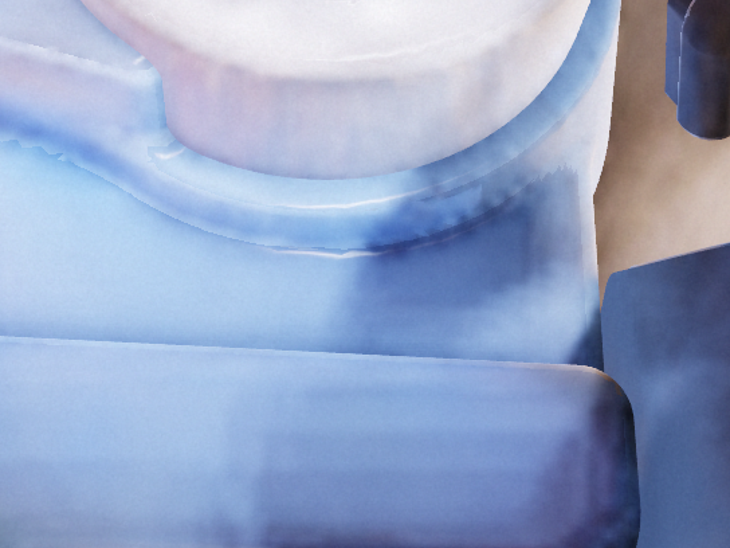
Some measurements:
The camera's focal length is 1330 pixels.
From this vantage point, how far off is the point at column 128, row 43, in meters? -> roughly 0.073 m
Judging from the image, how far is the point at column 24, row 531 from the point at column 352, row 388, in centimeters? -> roughly 1.8 cm
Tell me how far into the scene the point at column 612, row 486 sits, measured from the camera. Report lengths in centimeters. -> roughly 7.0 cm
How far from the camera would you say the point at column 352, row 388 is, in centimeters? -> roughly 7.1 cm
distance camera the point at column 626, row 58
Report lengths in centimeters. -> roughly 11.9 cm
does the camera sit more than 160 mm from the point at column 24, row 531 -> no
